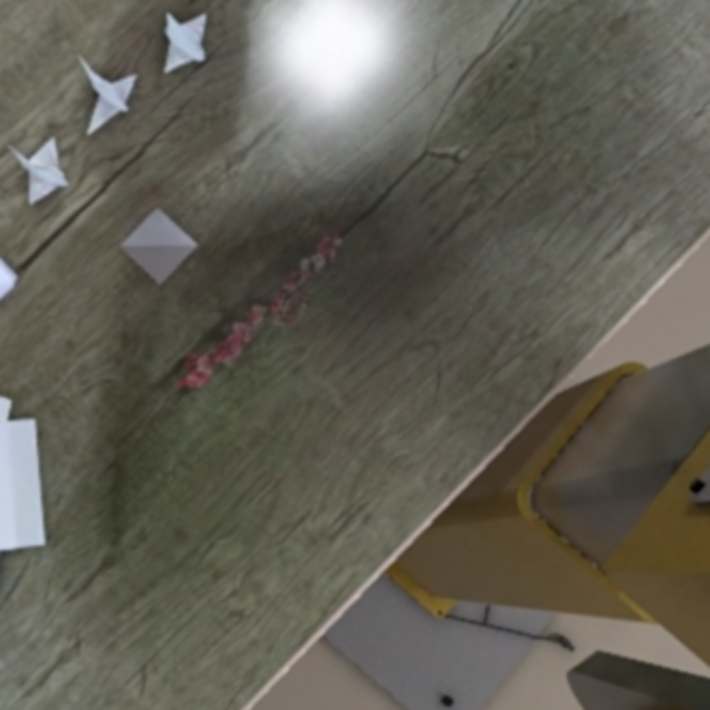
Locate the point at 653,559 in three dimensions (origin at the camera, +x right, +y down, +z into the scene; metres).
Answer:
(0.137, 0.095, 0.506)

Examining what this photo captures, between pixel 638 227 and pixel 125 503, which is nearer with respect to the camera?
pixel 125 503

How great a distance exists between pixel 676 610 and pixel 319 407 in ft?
1.265

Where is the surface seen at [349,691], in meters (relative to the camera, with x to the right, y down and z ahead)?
(-0.008, 0.485, 1.529)

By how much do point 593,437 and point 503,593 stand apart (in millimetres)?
387

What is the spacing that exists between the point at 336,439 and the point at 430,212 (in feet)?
0.660

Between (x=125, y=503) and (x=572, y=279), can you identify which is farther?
(x=572, y=279)

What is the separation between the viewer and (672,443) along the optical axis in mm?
659

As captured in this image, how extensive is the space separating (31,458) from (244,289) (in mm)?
212

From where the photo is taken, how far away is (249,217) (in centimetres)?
86.8

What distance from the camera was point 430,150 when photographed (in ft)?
2.967

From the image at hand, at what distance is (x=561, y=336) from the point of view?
2.927 ft

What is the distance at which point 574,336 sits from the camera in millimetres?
894

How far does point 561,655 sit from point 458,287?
0.889 meters

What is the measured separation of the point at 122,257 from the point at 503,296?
12.04 inches

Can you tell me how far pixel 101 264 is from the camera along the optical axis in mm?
841

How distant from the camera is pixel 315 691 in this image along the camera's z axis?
4.988 ft

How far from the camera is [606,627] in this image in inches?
63.39

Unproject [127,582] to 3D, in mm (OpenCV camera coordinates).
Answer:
(-172, 172, 797)

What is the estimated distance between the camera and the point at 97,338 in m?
0.829

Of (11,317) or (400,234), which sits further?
(400,234)
